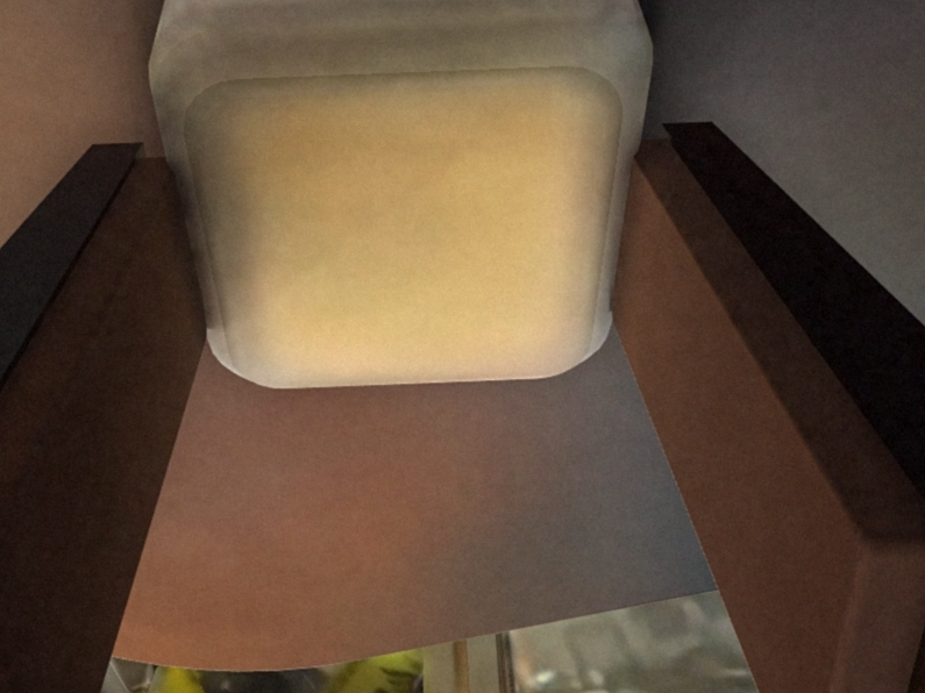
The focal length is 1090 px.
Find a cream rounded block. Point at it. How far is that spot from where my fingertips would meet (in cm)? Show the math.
Where the fingertips would meet: pixel (406, 239), depth: about 8.3 cm
Cream rounded block: pixel (355, 184), depth: about 7.4 cm
Ahead = object depth - fingertip depth = 7.4 - 8.3 = -0.9 cm
Right of the fingertips: about -0.3 cm
Down from the fingertips: about -0.3 cm
Straight-line distance = sqrt(ahead^2 + right^2 + down^2) = sqrt((-0.9)^2 + (-0.3)^2 + (-0.3)^2) = 1.0 cm
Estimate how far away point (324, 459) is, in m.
0.129
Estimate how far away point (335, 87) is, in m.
0.069
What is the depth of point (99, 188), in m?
0.072
